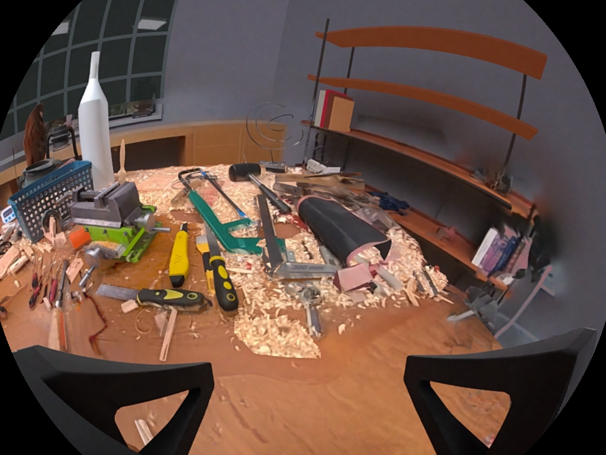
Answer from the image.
How far apart, point to point, are the wooden handled chisel at (65, 267) and the lantern at (67, 154)? I need it in centimetres. No need to be exact. 59 centimeters
Tell me the distance from the viewpoint to the bench vise at (129, 239). I need it in centimetres. No need to be exact. Depth: 30 centimeters.
Who's farther from the camera here, the wooden handled chisel at (65, 267) or the black rubber mallet at (254, 173)? Farther: the black rubber mallet
What's the camera's distance to the lantern at (67, 154)? I need it in centimetres. No need to be exact. The depth is 44 centimeters.
Report the depth value at the point at (305, 268). I need it in centimetres. No need to be exact. Approximately 36 centimeters.
